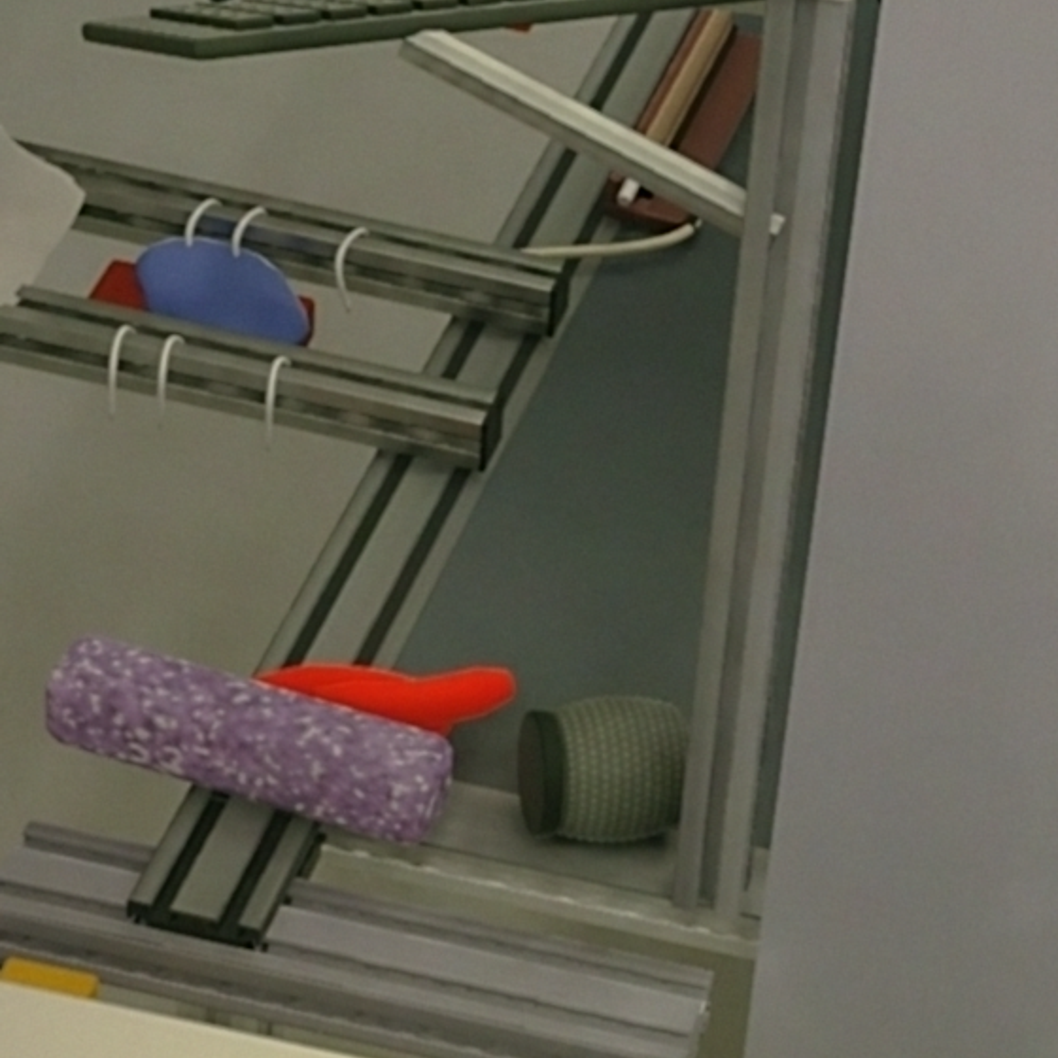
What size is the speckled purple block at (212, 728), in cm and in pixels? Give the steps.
Physical size ~ 18.6 cm
Edges: (45, 680), (449, 798)
Size in pixels = sqrt((449 - 45)**2 + (798 - 680)**2) = 421 px
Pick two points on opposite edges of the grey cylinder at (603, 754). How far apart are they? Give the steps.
Physical size ~ 6.2 cm
Edges: (603, 697), (603, 840)
Size in pixels = 840 - 697 = 143 px
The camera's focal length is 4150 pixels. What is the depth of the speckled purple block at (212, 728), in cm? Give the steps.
Distance from the camera = focal length * physical size / size in pixels = 4150 * 18.6 / 421 = 183.3 cm
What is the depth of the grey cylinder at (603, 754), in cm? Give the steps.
Distance from the camera = focal length * physical size / size in pixels = 4150 * 6.2 / 143 = 179.9 cm
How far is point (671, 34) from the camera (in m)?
2.41
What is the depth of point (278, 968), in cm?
176.4
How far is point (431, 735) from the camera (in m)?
1.82
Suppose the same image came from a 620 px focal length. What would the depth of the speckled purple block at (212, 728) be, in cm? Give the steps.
Distance from the camera = focal length * physical size / size in pixels = 620 * 18.6 / 421 = 27.4 cm
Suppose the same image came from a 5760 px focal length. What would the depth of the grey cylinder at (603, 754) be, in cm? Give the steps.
Distance from the camera = focal length * physical size / size in pixels = 5760 * 6.2 / 143 = 249.7 cm
